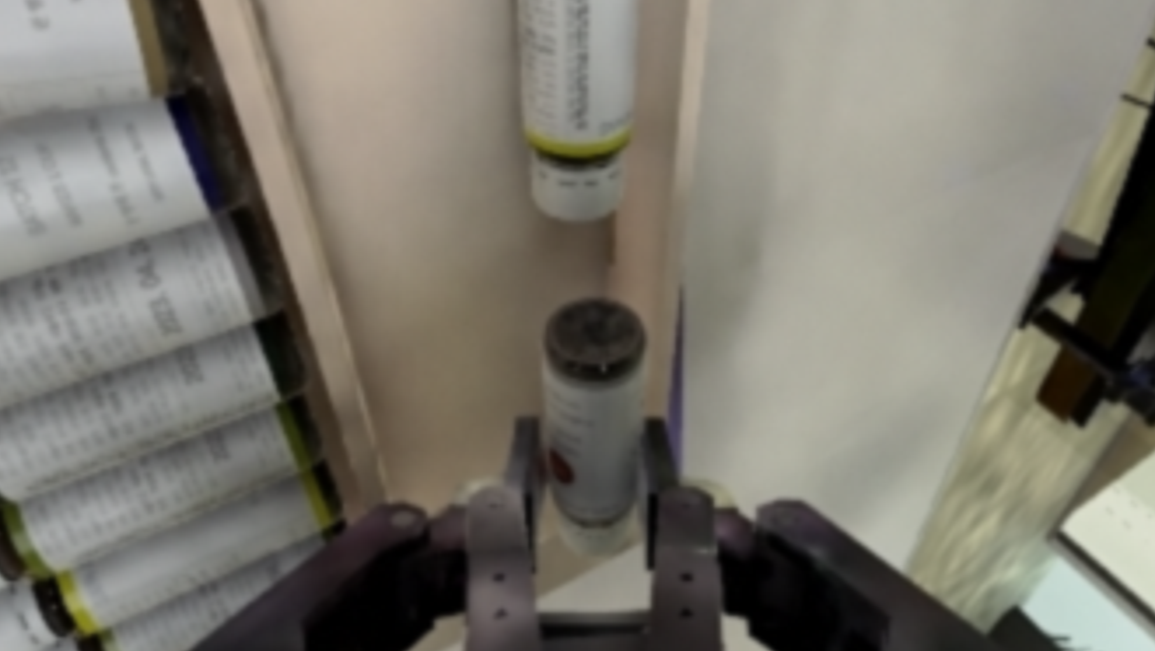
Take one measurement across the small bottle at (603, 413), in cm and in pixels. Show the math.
True size ≈ 2.3 cm
Edges: (546, 413), (644, 413)
Size in pixels = 644 - 546 = 98 px
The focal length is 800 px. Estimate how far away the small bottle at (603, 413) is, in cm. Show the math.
Depth = focal length * true size / size in pixels = 800 * 2.3 / 98 = 18.8 cm
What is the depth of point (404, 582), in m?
0.158
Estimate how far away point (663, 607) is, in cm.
13.0
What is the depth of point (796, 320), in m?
0.316
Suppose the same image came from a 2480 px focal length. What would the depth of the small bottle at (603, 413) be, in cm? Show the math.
Depth = focal length * true size / size in pixels = 2480 * 2.3 / 98 = 58.2 cm
